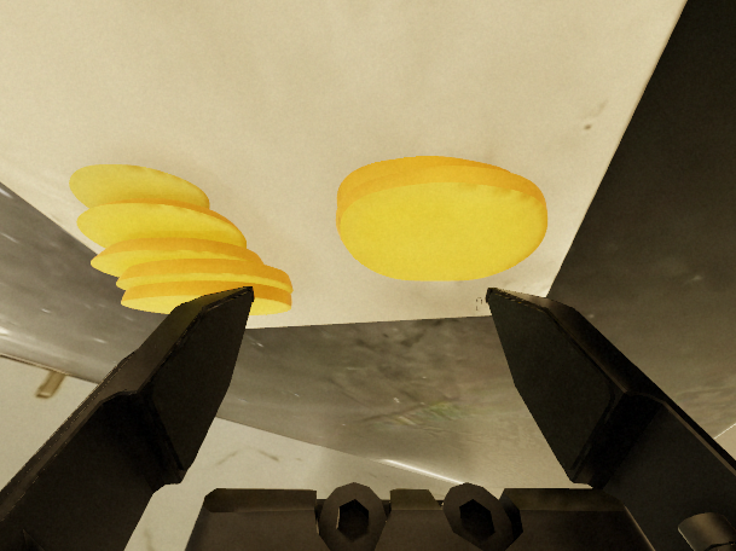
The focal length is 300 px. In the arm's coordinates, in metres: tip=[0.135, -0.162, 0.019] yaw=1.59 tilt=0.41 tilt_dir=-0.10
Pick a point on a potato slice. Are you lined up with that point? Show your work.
Potato slice: pixel (98, 187)
Going straight down, the gripper lands at: (371, 262)
Gap right in the picture ≈ -0.092 m
Gap up in the picture ≈ 0.025 m
Picture right, in the arm's axes = (cos(yaw), sin(yaw)) = (cos(1.59), sin(1.59)) = (-0.019, 1.000)
Picture up, in the arm's axes = (-sin(yaw), cos(yaw)) = (-1.000, -0.019)
Move = gap right · picture right + gap up · picture up = -0.092 · (-0.019, 1.000) + 0.025 · (-1.000, -0.019) = (-0.023, -0.092) m
Target = tip + move = (0.135, -0.162) + (-0.023, -0.092) = (0.112, -0.254) m
Length of the move = √((-0.023)² + (-0.092)²) = 0.095 m
Lined up (within 0.02 m)? 0.095 ≥ 0.02, so no
